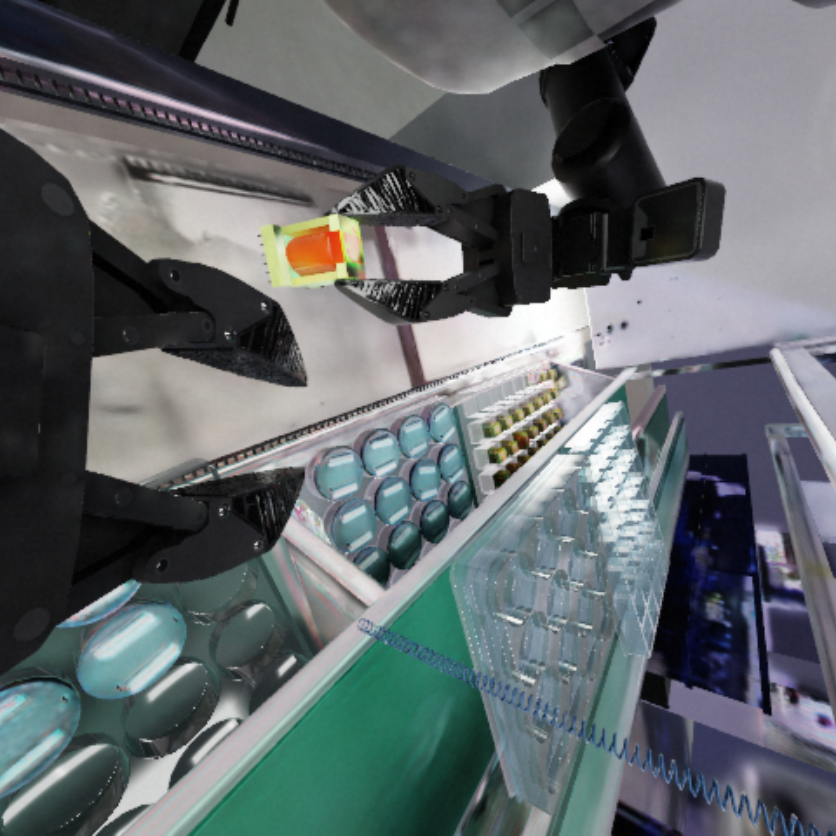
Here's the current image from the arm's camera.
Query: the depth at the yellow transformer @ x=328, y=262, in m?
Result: 0.204
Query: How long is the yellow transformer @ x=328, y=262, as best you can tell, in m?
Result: 0.055
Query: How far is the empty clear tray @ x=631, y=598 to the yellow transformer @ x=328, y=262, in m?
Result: 0.590
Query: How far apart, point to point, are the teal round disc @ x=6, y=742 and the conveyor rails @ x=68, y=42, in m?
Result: 0.489
